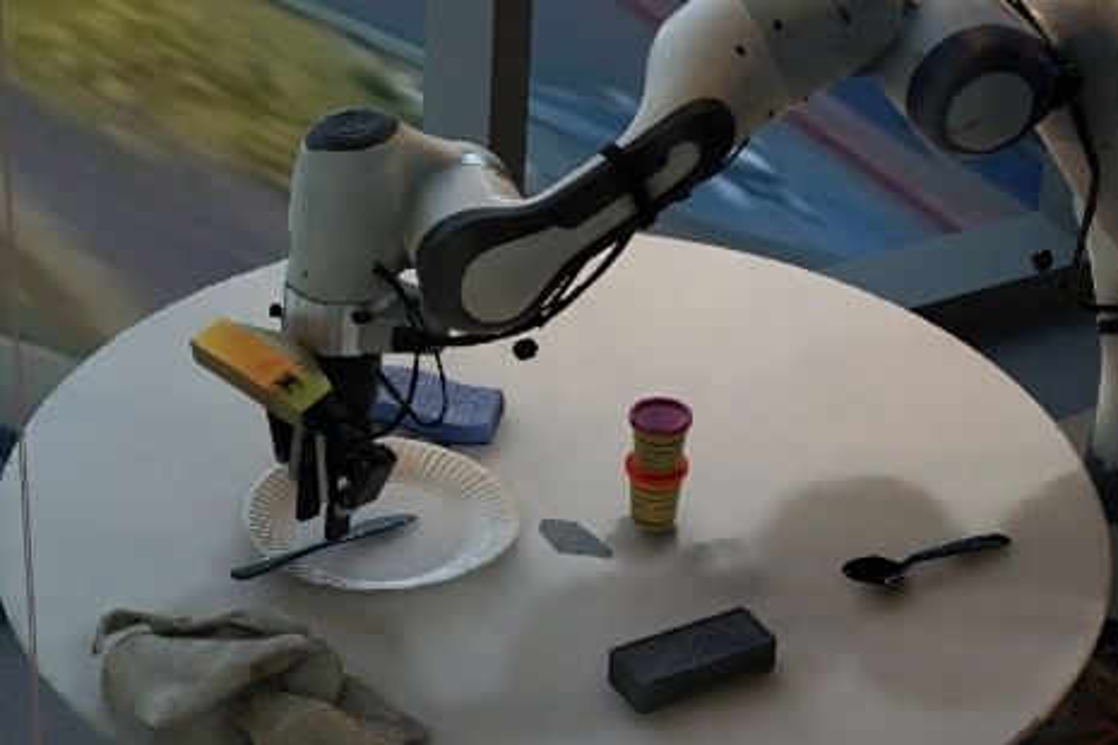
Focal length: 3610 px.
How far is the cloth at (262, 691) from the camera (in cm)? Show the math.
Real size ≈ 20.8 cm
Edges: (103, 697), (372, 688)
Size in pixels = √((372 - 103)² + (697 - 688)²) = 269 px
Distance = focal length × real size / size in pixels = 3610 × 20.8 / 269 = 279.1 cm
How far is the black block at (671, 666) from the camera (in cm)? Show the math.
Real size ≈ 13.2 cm
Edges: (611, 687), (771, 633)
Size in pixels = √((771 - 611)² + (687 - 633)²) = 169 px
Distance = focal length × real size / size in pixels = 3610 × 13.2 / 169 = 282.0 cm
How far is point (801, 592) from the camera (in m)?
2.894
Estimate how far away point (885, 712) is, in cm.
276.9
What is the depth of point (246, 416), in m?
3.117
